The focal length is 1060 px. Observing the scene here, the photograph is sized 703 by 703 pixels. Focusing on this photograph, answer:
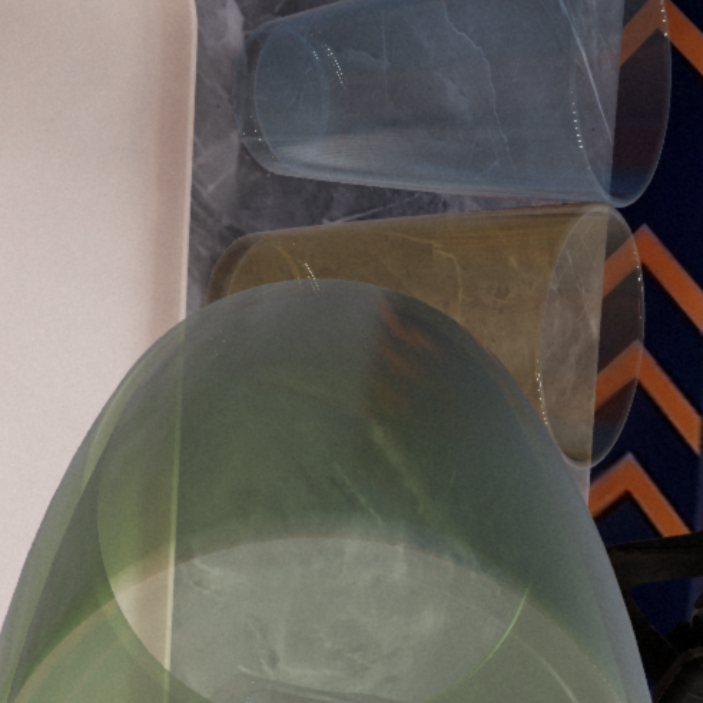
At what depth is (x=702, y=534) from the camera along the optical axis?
0.936ft

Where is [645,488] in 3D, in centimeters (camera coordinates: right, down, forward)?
(21.0, 9.8, 76.5)

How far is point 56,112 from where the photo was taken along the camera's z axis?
1.058 ft

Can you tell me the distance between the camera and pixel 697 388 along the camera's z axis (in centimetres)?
74.1

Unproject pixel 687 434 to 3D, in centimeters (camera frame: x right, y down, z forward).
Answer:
(23.5, 5.8, 74.6)

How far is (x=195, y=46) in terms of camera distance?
1.147ft

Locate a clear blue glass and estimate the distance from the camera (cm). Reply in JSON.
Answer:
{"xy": [517, 103], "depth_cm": 31.4}

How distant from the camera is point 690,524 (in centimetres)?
74.6

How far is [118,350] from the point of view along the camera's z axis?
35.2 centimetres

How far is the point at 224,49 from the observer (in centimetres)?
38.7

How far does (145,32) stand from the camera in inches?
13.73

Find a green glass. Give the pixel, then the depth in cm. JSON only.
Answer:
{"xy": [251, 594], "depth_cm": 7.5}
